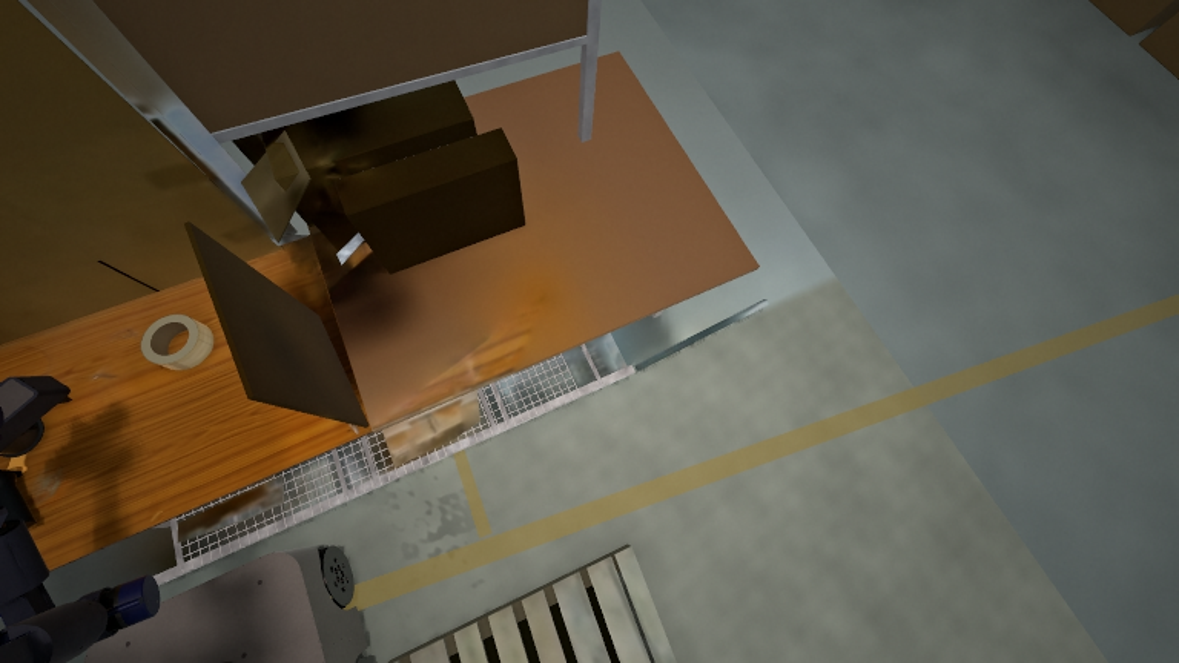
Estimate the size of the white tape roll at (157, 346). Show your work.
Actual span ≈ 11.2 cm
Opposite edges: (165, 366), (189, 317)
Span in the image = √((189 - 165)² + (366 - 317)²) = 55 px
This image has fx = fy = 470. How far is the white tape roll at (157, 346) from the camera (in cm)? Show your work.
Depth = focal length · actual span / span in the image = 470 · 11.2 / 55 = 95.7 cm
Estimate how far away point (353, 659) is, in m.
1.36
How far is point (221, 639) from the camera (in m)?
1.23
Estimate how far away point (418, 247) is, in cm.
109.2
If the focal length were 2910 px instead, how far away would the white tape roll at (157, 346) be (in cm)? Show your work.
Depth = focal length · actual span / span in the image = 2910 · 11.2 / 55 = 592.6 cm
